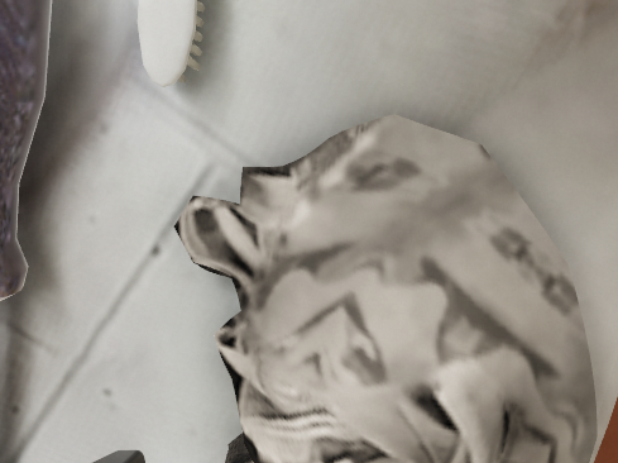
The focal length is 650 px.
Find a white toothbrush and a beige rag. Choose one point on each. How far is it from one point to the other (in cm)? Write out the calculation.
White toothbrush: pixel (159, 51), depth ≈ 13.2 cm
Beige rag: pixel (410, 271), depth ≈ 12.8 cm
Difference in the image plane ≈ 6.7 cm
Depth difference = 13.2 - 12.8 = 0.4 cm
Straight-line distance = √(difference in the image plane² + depth difference²) = √(6.7² + 0.4²) = 6.7 cm
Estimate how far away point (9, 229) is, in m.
0.145
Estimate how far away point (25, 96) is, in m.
0.132
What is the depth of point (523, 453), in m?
0.123
